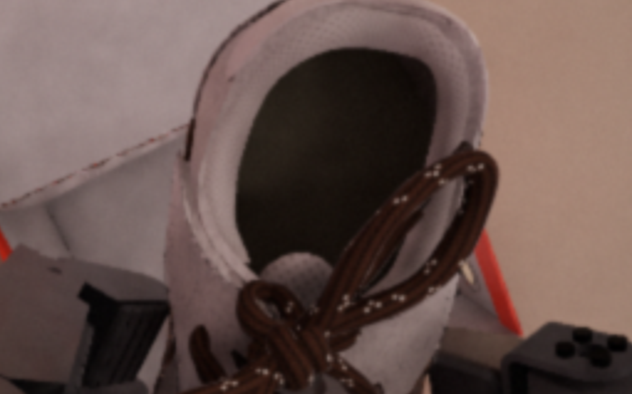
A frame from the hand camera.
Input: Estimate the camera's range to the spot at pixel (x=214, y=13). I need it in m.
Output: 0.310 meters.
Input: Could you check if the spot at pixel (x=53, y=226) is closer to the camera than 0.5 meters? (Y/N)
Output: Y.
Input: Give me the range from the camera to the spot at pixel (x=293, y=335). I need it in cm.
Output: 9.9 centimeters.
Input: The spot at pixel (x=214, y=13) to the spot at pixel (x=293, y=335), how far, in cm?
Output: 24.0 centimeters.
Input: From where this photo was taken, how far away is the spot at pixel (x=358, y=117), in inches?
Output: 6.5 inches.
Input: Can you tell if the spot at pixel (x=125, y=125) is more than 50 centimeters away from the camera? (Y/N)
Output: N.
